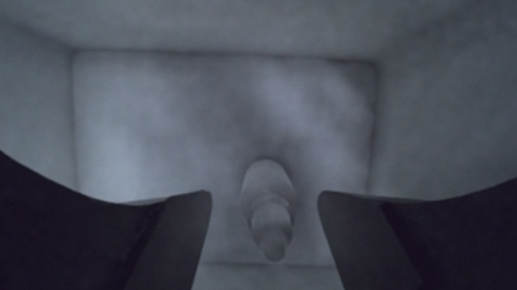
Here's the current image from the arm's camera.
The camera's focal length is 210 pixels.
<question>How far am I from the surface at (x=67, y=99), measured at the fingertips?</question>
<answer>14.6cm</answer>
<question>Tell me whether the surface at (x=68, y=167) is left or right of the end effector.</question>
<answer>Left</answer>
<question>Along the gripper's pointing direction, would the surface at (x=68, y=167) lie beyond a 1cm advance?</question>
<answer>Yes</answer>
